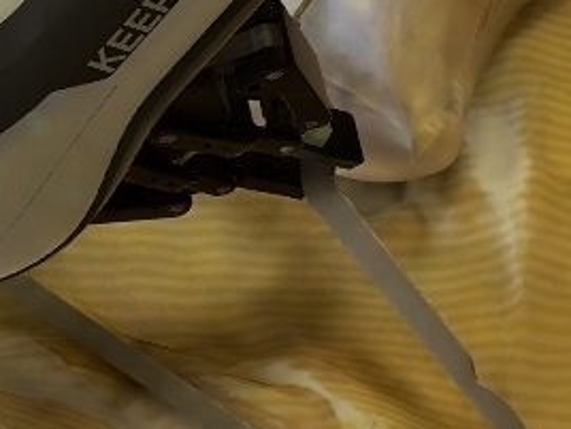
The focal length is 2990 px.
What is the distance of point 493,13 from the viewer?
123.8 cm

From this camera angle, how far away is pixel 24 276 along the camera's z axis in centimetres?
117.3

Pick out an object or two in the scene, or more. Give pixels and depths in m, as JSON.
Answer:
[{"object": "grey coat hanger", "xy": [448, 353], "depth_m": 1.063}]

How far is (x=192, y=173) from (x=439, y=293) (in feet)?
0.45

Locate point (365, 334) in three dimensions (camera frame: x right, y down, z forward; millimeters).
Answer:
(31, 46, 1150)

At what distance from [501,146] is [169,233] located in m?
0.14

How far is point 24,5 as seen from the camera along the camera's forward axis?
77.5 cm

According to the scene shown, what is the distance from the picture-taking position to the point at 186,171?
1.08 m

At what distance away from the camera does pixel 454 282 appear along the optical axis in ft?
3.85

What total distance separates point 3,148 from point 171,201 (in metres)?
0.31

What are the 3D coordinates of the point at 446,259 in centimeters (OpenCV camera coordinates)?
(6.4, 1.8, 118.4)

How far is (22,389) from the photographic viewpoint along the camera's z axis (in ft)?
3.70

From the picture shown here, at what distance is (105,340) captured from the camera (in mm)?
1139

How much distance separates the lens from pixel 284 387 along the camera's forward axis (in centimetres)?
111.8
